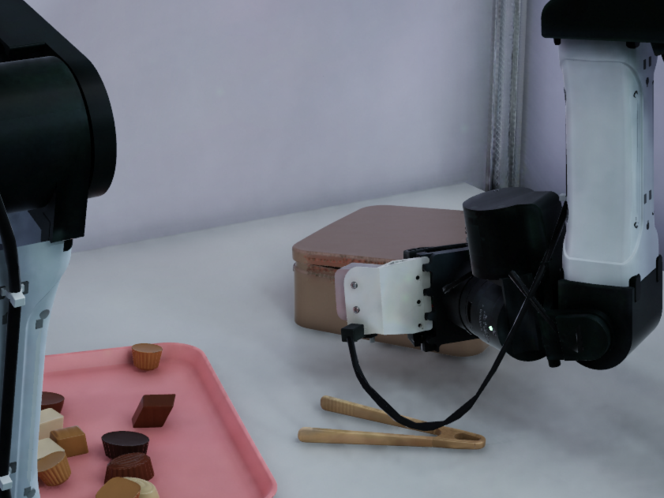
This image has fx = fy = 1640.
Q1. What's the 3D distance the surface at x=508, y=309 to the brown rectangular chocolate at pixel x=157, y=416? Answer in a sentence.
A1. The real-world distance between the surface at x=508, y=309 and the brown rectangular chocolate at pixel x=157, y=416 is approximately 29.0 centimetres.

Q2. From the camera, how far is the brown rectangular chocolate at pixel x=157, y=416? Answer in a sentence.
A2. The distance between the camera and the brown rectangular chocolate at pixel x=157, y=416 comes out to 128.0 centimetres.

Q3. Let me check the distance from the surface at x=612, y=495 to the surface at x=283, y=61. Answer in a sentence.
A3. Going straight from the surface at x=612, y=495 to the surface at x=283, y=61 covers 71.4 centimetres.

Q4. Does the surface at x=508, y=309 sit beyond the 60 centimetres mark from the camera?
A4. Yes

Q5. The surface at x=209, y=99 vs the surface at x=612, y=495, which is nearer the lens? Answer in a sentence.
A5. The nearer to the camera, of the surface at x=209, y=99 and the surface at x=612, y=495, is the surface at x=612, y=495.

